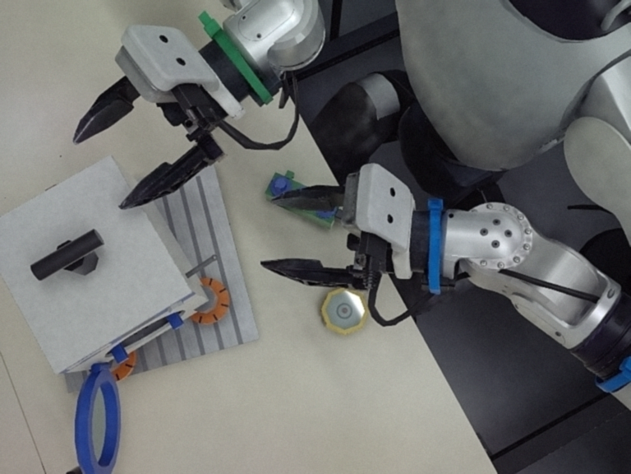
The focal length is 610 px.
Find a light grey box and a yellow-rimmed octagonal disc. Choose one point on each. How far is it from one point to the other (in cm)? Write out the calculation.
Light grey box: pixel (59, 272), depth ≈ 47.7 cm
Yellow-rimmed octagonal disc: pixel (343, 313), depth ≈ 62.6 cm
Offset in the image plane ≈ 23.7 cm
Depth offset = 62.6 − 47.7 = 14.9 cm
Total distance = √(offset in the image plane² + depth offset²) = √(23.7² + 14.9²) = 28.0 cm
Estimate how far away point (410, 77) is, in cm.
63.2
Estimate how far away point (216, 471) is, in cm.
60.2
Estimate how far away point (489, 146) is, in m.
0.51
